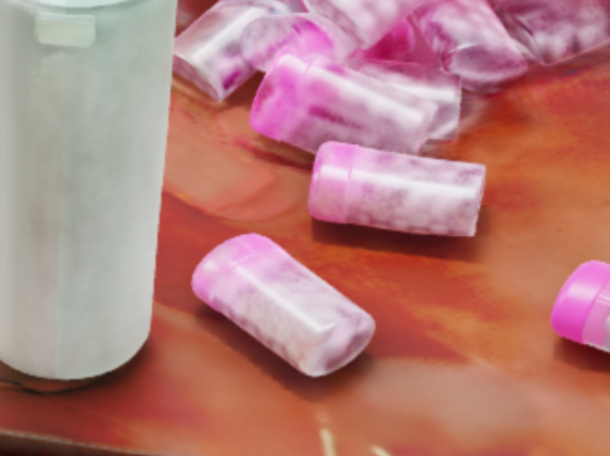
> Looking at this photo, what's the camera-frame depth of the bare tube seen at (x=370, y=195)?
1.72 meters.
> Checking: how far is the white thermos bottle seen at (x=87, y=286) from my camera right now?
1.62 meters.
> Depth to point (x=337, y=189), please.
1.72 meters.
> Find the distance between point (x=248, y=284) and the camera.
1.67 meters.
